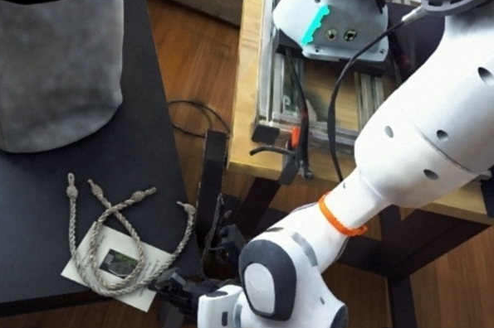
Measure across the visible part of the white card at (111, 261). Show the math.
Actual size ≈ 10.0 cm
Edges: (104, 278), (123, 234)
Size in the image = √((123 - 104)² + (278 - 234)²) = 48 px
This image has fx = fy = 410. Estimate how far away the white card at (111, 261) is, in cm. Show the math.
Depth = focal length · actual size / size in the image = 410 · 10.0 / 48 = 85.4 cm
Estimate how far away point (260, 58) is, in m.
0.756
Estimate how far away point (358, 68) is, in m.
0.748
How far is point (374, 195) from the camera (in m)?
0.509
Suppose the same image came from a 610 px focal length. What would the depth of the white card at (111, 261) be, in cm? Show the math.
Depth = focal length · actual size / size in the image = 610 · 10.0 / 48 = 127.1 cm
